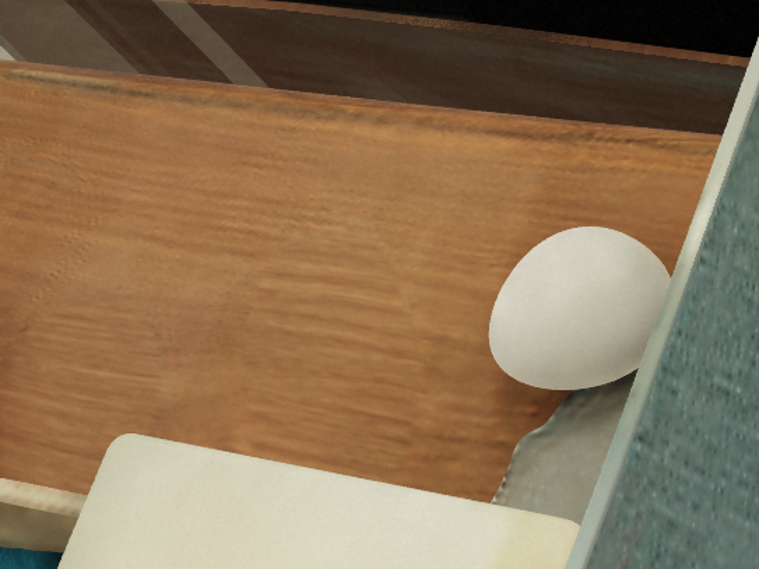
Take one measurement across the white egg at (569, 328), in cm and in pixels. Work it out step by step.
Real size ≈ 4.9 cm
Endpoints: (547, 388), (606, 228)
Size in the image = √((606 − 547)² + (388 − 228)²) = 171 px
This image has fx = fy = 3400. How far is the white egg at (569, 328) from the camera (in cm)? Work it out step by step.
Depth = focal length × real size ÷ size in the image = 3400 × 4.9 ÷ 171 = 97.4 cm
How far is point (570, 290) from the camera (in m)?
0.958
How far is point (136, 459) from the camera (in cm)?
91.5
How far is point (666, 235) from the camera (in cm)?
100.4
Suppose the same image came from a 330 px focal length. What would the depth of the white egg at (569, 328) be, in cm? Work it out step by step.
Depth = focal length × real size ÷ size in the image = 330 × 4.9 ÷ 171 = 9.5 cm
